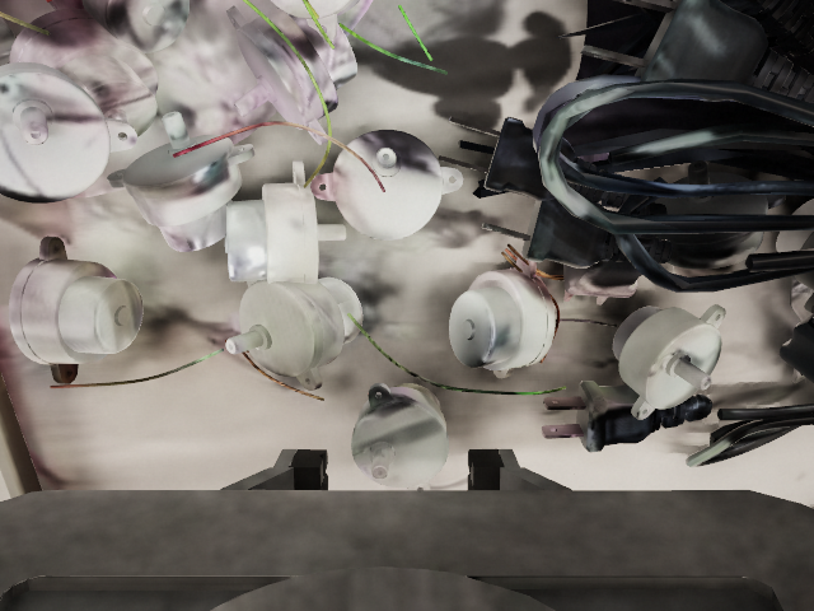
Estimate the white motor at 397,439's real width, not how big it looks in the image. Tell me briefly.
A gripper closing on the white motor at 397,439 needs an opening of about 33 millimeters.

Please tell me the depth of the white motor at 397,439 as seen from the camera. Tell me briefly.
Measured from the camera, the white motor at 397,439 is 213 millimeters away.

